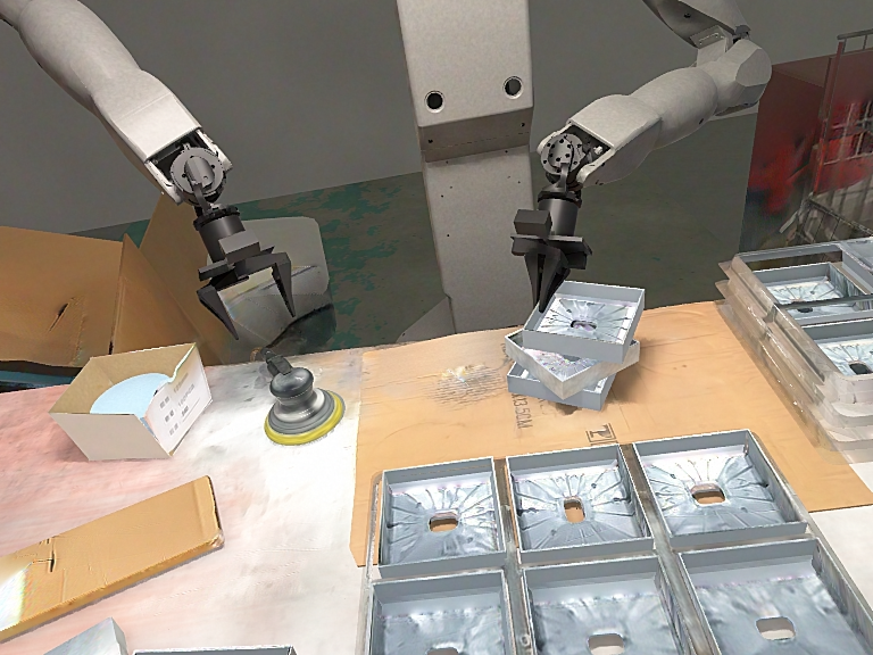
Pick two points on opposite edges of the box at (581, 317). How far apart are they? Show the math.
Real size ≈ 13.7 cm
Edges: (533, 310), (636, 327)
Size in the image = √((636 - 533)² + (327 - 310)²) = 104 px
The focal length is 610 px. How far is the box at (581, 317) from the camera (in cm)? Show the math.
Distance = focal length · real size / size in the image = 610 · 13.7 / 104 = 80.4 cm
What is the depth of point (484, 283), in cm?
117.5
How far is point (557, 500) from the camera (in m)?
0.688
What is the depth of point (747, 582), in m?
0.577
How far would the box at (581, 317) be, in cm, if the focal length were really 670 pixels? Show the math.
Distance = focal length · real size / size in the image = 670 · 13.7 / 104 = 88.3 cm
